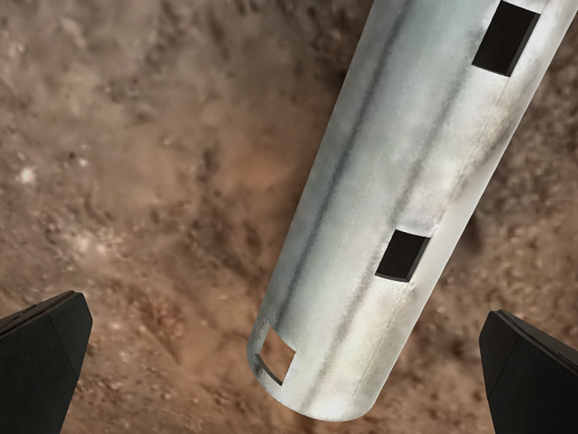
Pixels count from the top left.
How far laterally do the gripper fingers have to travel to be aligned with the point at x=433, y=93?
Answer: Around 4.1 cm to the right.
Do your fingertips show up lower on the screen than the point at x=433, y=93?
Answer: Yes.
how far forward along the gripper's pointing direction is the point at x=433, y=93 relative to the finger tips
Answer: 8.3 cm.
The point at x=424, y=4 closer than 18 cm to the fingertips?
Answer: yes
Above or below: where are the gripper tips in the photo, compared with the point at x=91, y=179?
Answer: In the photo, the gripper tips are below the point at x=91, y=179.
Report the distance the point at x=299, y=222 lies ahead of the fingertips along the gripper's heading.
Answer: 8.5 cm from the fingertips.
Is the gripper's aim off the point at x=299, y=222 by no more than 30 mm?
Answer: no
